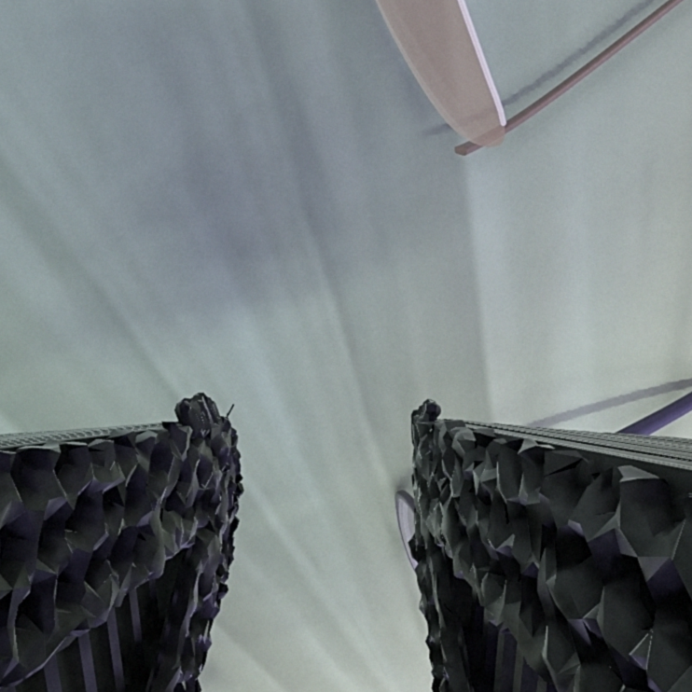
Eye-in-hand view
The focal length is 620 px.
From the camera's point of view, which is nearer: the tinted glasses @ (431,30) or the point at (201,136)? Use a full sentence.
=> Of the point at (201,136) and the tinted glasses @ (431,30), the one nearer the lens is the tinted glasses @ (431,30).
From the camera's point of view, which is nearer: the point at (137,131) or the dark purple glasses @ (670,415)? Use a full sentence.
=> Of the dark purple glasses @ (670,415) and the point at (137,131), the one nearer the lens is the point at (137,131).
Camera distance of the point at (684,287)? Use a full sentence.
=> The point at (684,287) has a depth from the camera of 192 mm.
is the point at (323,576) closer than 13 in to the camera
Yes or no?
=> Yes.
